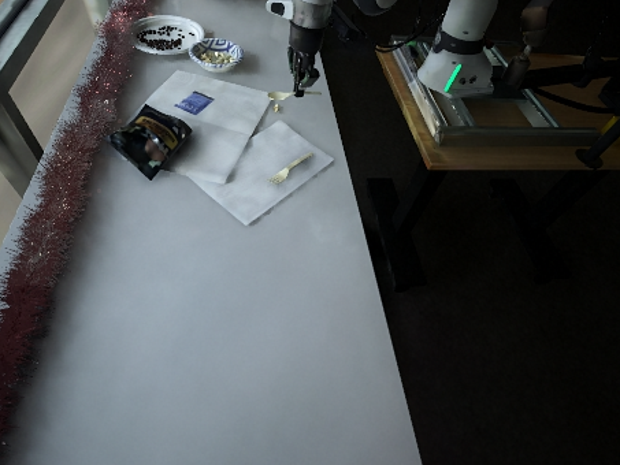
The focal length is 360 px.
**Question:** how far is the paper towel near (234,116) from the point at (611,252) in real life
Give it in millimeters. Just the number.
**Answer:** 2098

**Question:** How far does the red tinsel garland near (39,261) lie from the point of view of this shot in millimeters? Just the number.
**Answer:** 586

**Question:** In this image, is the point at (472,145) over 700 millimeters away from the camera? Answer yes or no.
**Answer:** Yes.

**Question:** Tell me which of the paper towel near (234,116) and the white plate near (181,23) sits nearer to the lens.
**Answer:** paper towel

**Question:** Depth estimate for the black packet near (151,144), please. Give it in millimeters. Just the number.
**Answer:** 730

**Question:** Tell me the depth offset from the point at (530,367) to the point at (448,231). Give it in millimeters. Just the number.
**Answer:** 362

